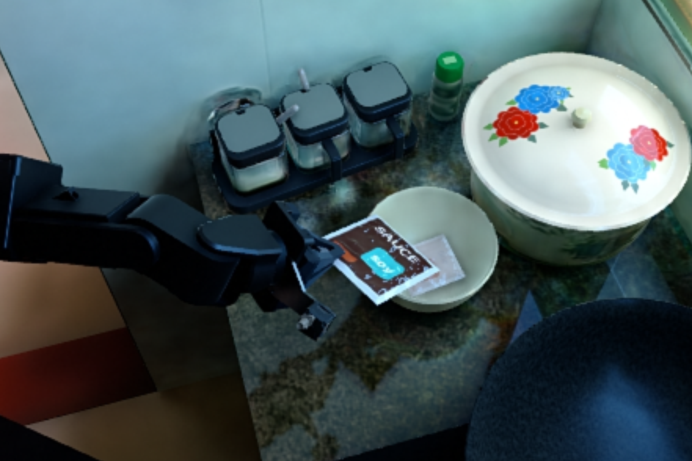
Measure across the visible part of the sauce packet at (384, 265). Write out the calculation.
Actual size ≈ 10.2 cm
Edge pixels: (344, 227), (407, 287)
Size in the image = √((407 - 344)² + (287 - 227)²) = 87 px
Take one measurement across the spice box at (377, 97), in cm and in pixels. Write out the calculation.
Actual size ≈ 10.8 cm
Edge pixels: (371, 66), (388, 145)
Size in the image = √((388 - 371)² + (145 - 66)²) = 81 px
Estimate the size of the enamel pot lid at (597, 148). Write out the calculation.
Actual size ≈ 26.8 cm
Edge pixels: (466, 105), (687, 178)
Size in the image = √((687 - 466)² + (178 - 105)²) = 233 px
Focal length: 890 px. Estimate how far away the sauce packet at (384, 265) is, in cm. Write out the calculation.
Distance from the camera = focal length × actual size / size in the image = 890 × 10.2 / 87 = 104.3 cm
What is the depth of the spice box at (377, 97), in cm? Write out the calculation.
Distance from the camera = focal length × actual size / size in the image = 890 × 10.8 / 81 = 118.7 cm
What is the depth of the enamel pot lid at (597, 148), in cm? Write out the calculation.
Distance from the camera = focal length × actual size / size in the image = 890 × 26.8 / 233 = 102.4 cm
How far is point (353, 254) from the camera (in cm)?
98.3
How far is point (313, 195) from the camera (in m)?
1.181
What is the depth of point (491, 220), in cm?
109.5
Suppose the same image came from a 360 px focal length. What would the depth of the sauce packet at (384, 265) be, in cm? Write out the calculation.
Distance from the camera = focal length × actual size / size in the image = 360 × 10.2 / 87 = 42.2 cm
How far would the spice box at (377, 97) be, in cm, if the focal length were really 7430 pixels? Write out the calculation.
Distance from the camera = focal length × actual size / size in the image = 7430 × 10.8 / 81 = 990.7 cm
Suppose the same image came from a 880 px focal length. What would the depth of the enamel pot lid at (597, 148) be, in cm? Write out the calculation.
Distance from the camera = focal length × actual size / size in the image = 880 × 26.8 / 233 = 101.2 cm
